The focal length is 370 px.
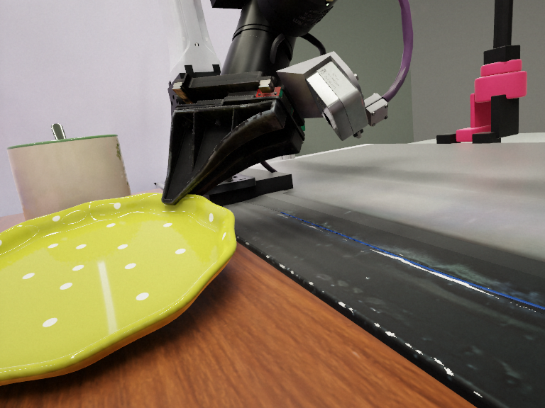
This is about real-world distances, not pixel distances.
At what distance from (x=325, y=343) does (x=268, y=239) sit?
0.510ft

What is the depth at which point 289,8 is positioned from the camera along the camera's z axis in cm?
28.4

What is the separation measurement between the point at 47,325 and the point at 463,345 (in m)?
0.198

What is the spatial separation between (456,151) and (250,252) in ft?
1.702

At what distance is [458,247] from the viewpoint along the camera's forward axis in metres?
0.234

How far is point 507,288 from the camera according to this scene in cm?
18.2

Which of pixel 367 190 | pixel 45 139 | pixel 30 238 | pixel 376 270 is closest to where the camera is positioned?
pixel 376 270

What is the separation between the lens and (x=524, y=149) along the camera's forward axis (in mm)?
579

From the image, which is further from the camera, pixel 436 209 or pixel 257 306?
pixel 436 209

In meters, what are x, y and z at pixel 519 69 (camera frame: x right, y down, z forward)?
(0.461, -0.252, 0.685)

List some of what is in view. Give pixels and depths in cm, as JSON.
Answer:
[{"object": "yellow green plate", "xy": [116, 249], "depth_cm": 26.0}]

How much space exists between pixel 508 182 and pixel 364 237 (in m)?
0.209

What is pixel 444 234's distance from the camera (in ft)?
0.855

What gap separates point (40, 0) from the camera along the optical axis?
0.683m

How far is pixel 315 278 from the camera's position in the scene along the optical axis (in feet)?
0.740

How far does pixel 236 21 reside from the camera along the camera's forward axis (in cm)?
84.1

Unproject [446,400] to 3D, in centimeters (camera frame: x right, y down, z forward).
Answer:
(5.8, 6.6, 12.3)

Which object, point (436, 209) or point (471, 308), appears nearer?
point (471, 308)
